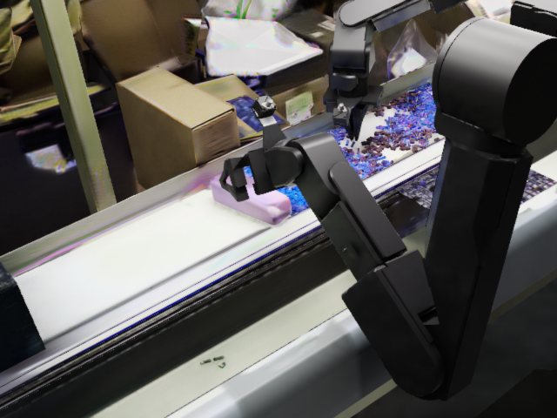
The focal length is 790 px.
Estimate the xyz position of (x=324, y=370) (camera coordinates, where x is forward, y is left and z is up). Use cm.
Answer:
(109.9, -6.3, -22.4)

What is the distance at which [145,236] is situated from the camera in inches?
53.39

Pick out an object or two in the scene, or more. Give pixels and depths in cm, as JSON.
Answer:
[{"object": "conveyor rail", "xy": [107, 340], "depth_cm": 116.7}, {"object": "long brown carton", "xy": [184, 120], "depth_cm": 141.4}]

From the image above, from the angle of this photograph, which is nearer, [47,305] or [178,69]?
[47,305]

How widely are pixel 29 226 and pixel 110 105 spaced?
403mm

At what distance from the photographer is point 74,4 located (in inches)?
94.43

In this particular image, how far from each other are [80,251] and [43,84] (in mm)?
935

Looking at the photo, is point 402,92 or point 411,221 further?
point 402,92

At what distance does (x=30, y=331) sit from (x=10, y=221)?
1078 mm

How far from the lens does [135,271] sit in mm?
1281

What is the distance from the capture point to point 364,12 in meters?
1.380

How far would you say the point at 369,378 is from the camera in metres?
1.169

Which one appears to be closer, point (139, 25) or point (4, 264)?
point (4, 264)

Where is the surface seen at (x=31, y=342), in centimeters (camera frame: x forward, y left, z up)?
(112.8, 35.3, -19.1)

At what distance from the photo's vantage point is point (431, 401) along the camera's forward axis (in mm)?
2020

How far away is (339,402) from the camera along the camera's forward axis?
1.149 meters

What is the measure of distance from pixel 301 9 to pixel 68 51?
1.844 m

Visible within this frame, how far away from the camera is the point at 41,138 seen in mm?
2045
